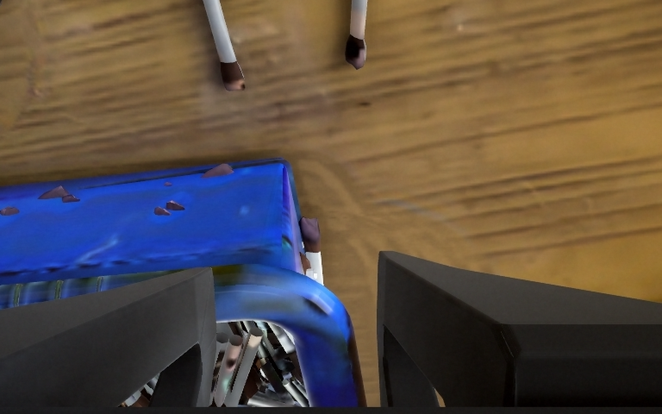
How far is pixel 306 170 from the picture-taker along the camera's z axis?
22.1 cm

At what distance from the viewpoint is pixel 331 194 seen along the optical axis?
226 mm

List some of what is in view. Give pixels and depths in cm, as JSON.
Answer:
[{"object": "small white stick", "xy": [356, 58], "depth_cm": 19.4}]

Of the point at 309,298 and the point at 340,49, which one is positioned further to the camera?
the point at 340,49

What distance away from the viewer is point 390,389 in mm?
111

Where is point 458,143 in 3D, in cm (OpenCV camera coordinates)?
(3.4, -1.7, 21.4)

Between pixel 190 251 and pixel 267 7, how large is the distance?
62 mm

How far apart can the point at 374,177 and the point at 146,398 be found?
8.9cm

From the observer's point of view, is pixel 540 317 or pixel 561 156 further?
pixel 561 156

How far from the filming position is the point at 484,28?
0.19 metres

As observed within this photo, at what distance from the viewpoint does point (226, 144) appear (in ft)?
0.71

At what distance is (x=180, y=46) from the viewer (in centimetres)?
19.9

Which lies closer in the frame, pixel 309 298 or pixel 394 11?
pixel 309 298

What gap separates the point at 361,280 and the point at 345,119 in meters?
0.06

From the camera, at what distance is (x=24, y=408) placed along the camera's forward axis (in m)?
0.05

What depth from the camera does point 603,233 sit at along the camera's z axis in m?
0.23

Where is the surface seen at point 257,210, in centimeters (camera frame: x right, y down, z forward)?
(-1.8, 0.1, 19.3)

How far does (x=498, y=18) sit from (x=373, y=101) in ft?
0.12
